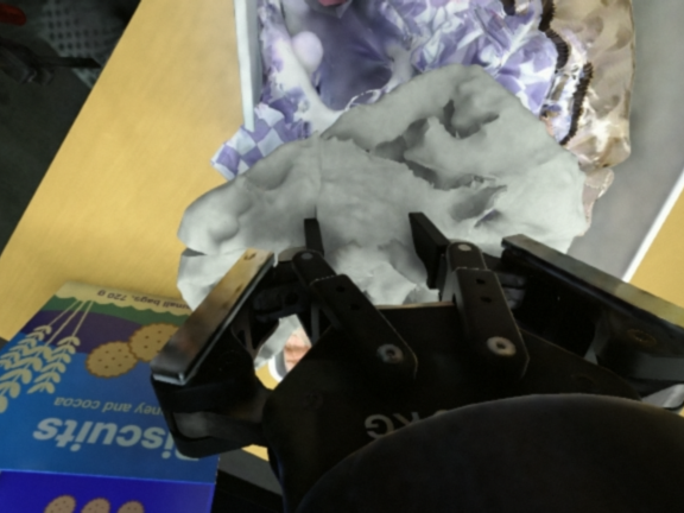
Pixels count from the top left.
The z-distance from the camera to the spot at pixel (261,134) is 7.9 inches.
The image puts the spot at pixel (601,248) at a depth of 12.1 inches.
Of the pair the spot at pixel (607,195) and the spot at pixel (407,194), the one farther out is the spot at pixel (607,195).
The image puts the spot at pixel (485,118) at a depth of 6.6 inches.
Between the spot at pixel (340,153) and the spot at pixel (198,487), the one lying at greater depth is the spot at pixel (198,487).
As the crow flies, the spot at pixel (485,118) to the spot at pixel (340,153) is 2.8 inches.
